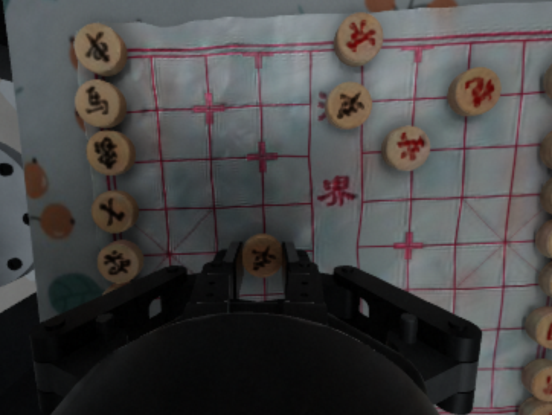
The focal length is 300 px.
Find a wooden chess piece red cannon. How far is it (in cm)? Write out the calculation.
Location: (473, 96)
Opposite edges: (474, 68), (474, 115)
Apparent span = 115 - 68 = 47 px
Real span ≈ 2.4 cm
Depth = focal length · real span / apparent span = 300 · 2.4 / 47 = 15.3 cm
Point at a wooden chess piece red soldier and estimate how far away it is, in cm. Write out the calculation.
Location: (356, 38)
Opposite edges: (341, 22), (374, 56)
Apparent span = √((374 - 341)² + (56 - 22)²) = 47 px
Real span ≈ 2.4 cm
Depth = focal length · real span / apparent span = 300 · 2.4 / 47 = 15.3 cm
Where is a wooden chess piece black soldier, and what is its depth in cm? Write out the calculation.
Location: (256, 247)
Opposite edges: (262, 233), (262, 277)
Apparent span = 277 - 233 = 44 px
Real span ≈ 2.6 cm
Depth = focal length · real span / apparent span = 300 · 2.6 / 44 = 17.7 cm
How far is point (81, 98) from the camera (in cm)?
16.3
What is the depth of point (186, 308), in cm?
8.4
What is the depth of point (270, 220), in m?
0.184
